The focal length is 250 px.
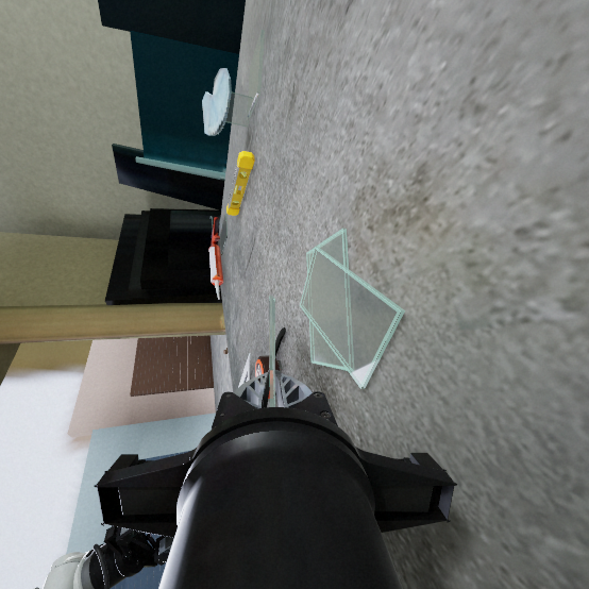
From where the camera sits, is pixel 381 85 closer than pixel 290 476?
No

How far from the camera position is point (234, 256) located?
87.6cm

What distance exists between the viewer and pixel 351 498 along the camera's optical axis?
7.8 cm

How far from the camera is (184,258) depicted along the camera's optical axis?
1938 millimetres

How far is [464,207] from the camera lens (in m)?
0.171

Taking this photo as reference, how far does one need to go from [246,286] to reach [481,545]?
0.632 m

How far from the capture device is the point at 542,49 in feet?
0.460

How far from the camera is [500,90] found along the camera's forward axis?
0.156m

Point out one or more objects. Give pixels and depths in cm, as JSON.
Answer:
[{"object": "orange caulk gun", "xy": [216, 280], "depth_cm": 109.3}, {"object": "yellow spirit level", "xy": [233, 203], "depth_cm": 76.7}]

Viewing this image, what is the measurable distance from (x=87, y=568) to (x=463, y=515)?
673mm

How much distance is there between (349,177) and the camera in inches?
10.93

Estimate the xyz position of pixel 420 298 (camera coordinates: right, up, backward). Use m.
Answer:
(0.089, -0.003, -0.197)

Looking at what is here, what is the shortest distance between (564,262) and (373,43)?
9.93 inches

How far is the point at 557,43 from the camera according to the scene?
0.445 ft

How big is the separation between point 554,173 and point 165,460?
21.8 cm

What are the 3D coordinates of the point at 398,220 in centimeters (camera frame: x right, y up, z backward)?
(8.0, 6.0, -21.7)

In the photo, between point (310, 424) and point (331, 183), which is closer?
point (310, 424)

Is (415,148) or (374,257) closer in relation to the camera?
(415,148)
